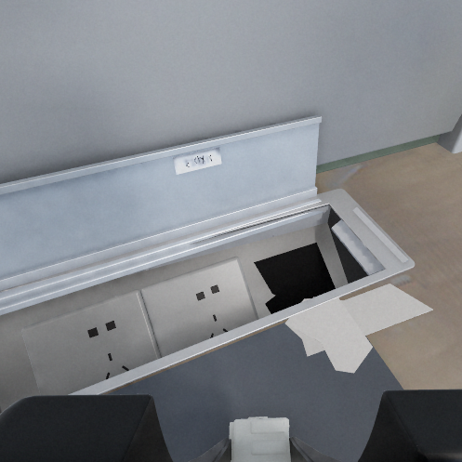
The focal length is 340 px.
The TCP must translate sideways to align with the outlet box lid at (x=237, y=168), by 1.4 cm to the left.
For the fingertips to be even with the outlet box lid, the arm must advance 16.9 cm.
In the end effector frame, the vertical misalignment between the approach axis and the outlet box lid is 9.1 cm up.
